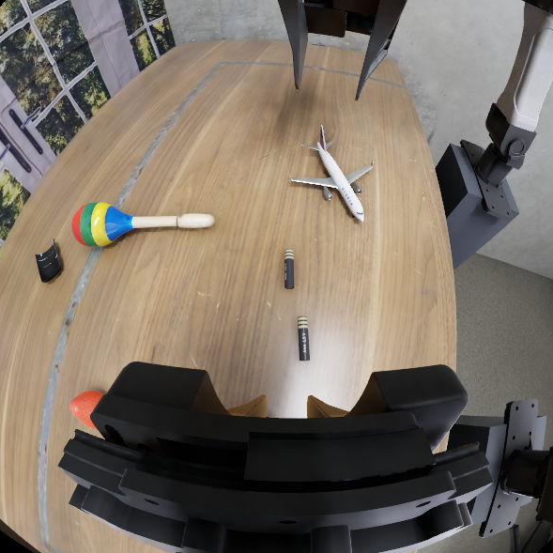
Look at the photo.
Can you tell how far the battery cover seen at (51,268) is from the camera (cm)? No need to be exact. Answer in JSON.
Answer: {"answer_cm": 28}
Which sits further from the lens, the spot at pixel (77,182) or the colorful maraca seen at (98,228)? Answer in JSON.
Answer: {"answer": "spot at pixel (77,182)"}
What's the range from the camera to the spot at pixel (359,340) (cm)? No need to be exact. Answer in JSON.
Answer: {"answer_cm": 26}
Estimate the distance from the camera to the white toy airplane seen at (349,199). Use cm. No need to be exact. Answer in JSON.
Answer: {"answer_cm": 30}
